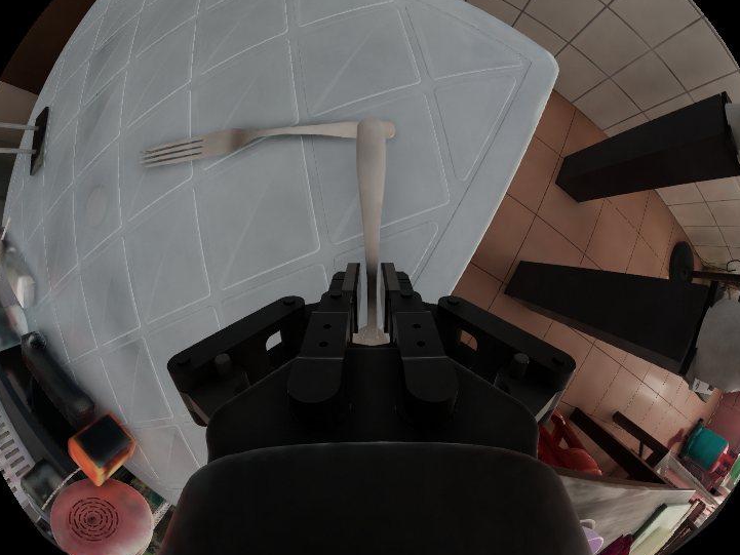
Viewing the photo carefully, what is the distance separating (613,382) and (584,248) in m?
0.75

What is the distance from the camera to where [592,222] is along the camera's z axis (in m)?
0.97

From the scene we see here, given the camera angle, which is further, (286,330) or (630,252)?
(630,252)

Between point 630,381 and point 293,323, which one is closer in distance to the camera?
point 293,323

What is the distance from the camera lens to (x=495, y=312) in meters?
1.01

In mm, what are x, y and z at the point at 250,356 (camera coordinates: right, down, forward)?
(-40, 27, 90)

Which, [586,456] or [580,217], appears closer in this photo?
[586,456]

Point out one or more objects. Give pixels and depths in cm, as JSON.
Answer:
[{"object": "fork", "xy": [210, 141], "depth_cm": 22.1}, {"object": "pink disc", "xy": [131, 498], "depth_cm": 22.1}, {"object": "orange box", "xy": [113, 441], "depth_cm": 23.6}, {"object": "utensil", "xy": [367, 142], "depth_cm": 15.5}]

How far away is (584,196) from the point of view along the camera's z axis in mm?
885

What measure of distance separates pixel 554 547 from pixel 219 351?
0.09 m

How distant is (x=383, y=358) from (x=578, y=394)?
148.2cm

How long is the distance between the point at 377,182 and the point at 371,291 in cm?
6.1

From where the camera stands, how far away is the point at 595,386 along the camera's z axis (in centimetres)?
105.0

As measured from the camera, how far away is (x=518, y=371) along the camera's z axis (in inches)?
3.03

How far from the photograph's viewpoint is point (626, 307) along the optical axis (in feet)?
1.40

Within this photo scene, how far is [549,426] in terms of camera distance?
1070 mm

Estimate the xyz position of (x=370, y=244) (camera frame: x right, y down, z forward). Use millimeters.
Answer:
(0, -18, 156)

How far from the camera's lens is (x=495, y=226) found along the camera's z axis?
979mm
